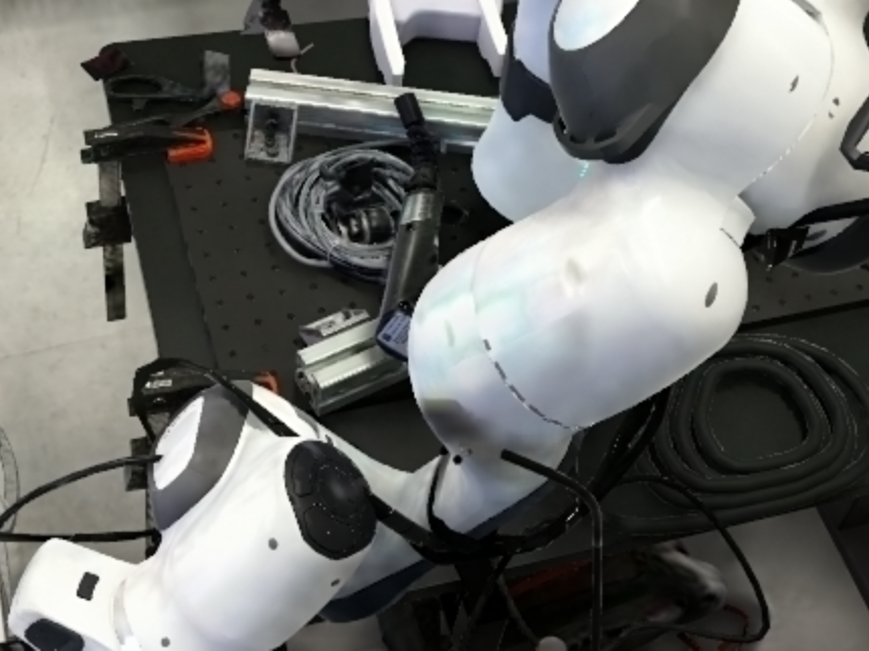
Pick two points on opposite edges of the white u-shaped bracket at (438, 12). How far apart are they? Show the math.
Physical span ≈ 12.7 cm
Edges: (370, 20), (500, 6)
Apparent span = √((500 − 370)² + (20 − 6)²) = 131 px
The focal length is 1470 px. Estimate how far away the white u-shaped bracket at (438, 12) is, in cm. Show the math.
Depth = focal length × physical span / apparent span = 1470 × 12.7 / 131 = 142.5 cm
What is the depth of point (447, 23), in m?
1.416
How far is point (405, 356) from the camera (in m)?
1.081
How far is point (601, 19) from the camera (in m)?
0.668
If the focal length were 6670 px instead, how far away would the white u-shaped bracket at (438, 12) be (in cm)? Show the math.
Depth = focal length × physical span / apparent span = 6670 × 12.7 / 131 = 646.6 cm
